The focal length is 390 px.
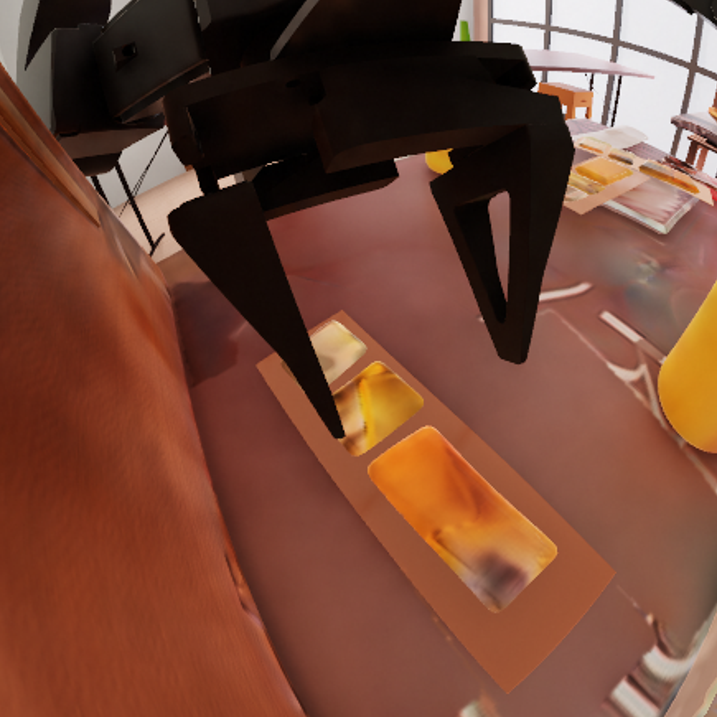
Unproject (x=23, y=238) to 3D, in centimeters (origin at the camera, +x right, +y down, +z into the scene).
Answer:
(-8.2, -2.9, 6.7)

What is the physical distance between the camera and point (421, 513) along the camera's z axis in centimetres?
12.7

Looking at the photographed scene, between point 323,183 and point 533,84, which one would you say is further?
point 323,183

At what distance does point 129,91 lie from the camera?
16.8 cm

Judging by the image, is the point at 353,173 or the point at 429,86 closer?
the point at 429,86

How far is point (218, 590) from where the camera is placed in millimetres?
99

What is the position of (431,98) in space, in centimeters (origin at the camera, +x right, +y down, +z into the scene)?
(1.7, -6.4, 7.9)

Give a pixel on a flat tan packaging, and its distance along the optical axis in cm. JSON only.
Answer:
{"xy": [454, 483], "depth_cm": 13.3}

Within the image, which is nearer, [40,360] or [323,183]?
[40,360]

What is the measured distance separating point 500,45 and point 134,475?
0.506 feet

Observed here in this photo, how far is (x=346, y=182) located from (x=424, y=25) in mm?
62

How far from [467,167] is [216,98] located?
84 mm

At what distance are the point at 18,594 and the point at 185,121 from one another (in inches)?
3.57

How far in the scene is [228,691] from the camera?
0.212 feet

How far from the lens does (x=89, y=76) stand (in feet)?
0.540

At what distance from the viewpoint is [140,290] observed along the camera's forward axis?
0.165 metres

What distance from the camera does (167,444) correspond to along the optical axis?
0.124m

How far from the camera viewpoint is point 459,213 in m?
0.137
